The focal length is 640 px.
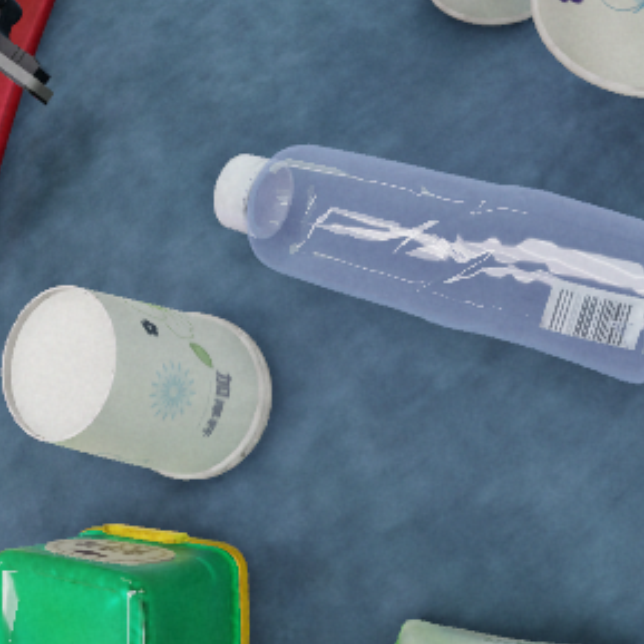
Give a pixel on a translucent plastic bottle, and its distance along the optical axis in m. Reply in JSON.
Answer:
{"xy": [489, 275], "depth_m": 0.194}

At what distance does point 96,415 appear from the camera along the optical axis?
0.614 feet

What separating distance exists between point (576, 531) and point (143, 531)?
17.5 cm

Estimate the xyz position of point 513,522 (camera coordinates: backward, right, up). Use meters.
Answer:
(-0.223, 0.070, -0.076)

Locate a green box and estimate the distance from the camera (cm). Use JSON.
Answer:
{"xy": [70, 629], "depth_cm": 20.1}

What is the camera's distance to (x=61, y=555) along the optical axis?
0.215 m

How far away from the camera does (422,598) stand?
0.229 m

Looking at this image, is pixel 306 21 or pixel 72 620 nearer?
pixel 72 620

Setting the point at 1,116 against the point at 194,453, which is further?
the point at 1,116

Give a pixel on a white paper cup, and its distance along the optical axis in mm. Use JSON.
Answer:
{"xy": [130, 386], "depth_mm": 195}

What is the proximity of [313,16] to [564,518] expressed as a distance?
267 mm

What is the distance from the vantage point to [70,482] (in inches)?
11.65

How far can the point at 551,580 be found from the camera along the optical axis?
0.213 metres

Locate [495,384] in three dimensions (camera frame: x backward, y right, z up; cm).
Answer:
(-23.7, 6.6, -2.5)

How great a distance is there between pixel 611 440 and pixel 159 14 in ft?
1.108

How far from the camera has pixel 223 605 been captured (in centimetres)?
23.8

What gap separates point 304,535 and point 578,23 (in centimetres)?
21.2

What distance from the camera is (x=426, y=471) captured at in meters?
0.239

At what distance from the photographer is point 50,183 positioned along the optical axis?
1.134 ft
